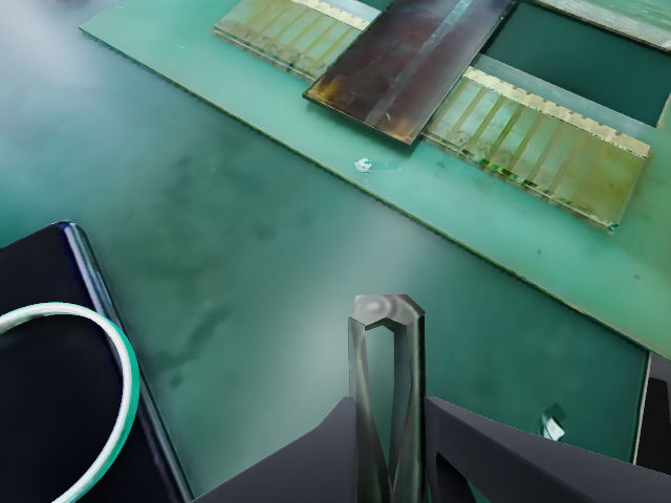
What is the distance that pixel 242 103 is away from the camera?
236 millimetres

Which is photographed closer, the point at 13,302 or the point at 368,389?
the point at 368,389

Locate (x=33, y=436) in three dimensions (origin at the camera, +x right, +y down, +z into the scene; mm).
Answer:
(-118, 72, 152)

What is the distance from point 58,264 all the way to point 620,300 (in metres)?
0.26

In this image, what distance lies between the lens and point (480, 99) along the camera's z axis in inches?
9.03

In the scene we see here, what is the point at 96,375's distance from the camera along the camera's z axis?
0.16m

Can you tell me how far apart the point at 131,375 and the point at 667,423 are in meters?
0.84

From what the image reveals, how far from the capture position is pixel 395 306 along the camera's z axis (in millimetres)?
107

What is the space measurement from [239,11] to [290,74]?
68mm

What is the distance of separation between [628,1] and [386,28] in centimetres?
17.6

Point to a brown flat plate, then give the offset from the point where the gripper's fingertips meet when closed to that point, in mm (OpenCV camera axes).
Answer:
(384, 79), offset (15, -145, 128)

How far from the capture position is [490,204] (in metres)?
0.20

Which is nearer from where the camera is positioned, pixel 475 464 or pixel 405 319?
pixel 475 464

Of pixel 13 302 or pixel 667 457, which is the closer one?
pixel 13 302

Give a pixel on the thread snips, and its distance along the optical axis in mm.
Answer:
[408, 344], 103 mm

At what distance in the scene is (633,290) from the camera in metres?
0.18

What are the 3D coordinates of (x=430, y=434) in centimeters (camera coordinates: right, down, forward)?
(2.2, 4.3, 9.2)

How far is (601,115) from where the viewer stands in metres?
0.23

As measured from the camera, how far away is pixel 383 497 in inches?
3.58
